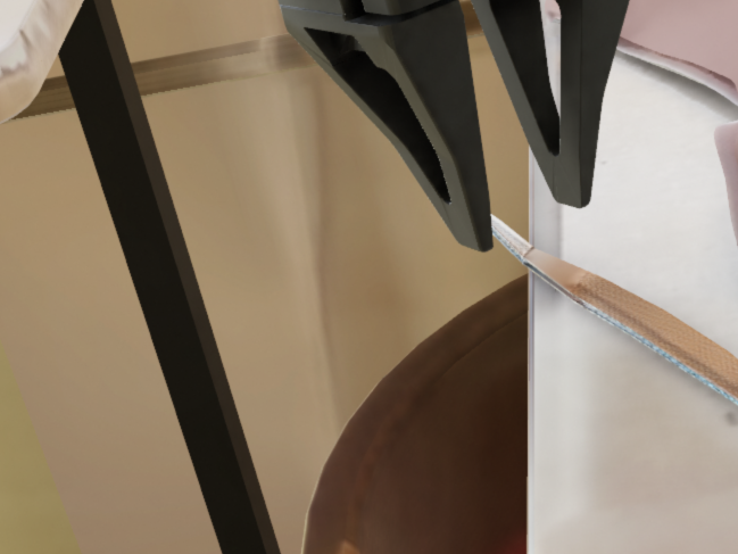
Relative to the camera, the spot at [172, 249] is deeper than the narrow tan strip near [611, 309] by 2.9 ft.
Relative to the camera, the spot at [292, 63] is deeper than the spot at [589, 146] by 2.8 ft.
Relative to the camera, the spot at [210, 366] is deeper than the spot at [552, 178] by 3.1 ft.
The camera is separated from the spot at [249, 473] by 5.1 ft.
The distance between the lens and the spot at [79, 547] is 5.5 ft.
